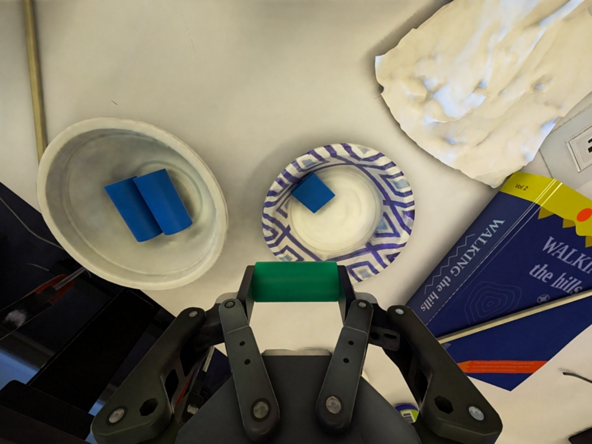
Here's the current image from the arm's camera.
From the wrist cam's point of view, where is the wooden stick seen at column 470, row 330 relative to the gripper's aim, horizontally and vertically?
Options: left by 201 mm and up by 116 mm | right by 201 mm and up by 116 mm | left by 201 mm and down by 116 mm | right by 201 mm and down by 116 mm
right by 201 mm and down by 116 mm
Teleop check: in the wrist view, should I jog up or down to line up with the blue block seen at column 175, row 218, and how far?
Up by 20 mm
To center the stick seen at column 37, row 99 on the gripper's axis, what sideways and vertical motion is required?
Options: right by 236 mm and up by 125 mm | left by 236 mm and up by 125 mm | left by 236 mm and down by 125 mm | right by 236 mm and down by 125 mm
left by 236 mm and up by 125 mm
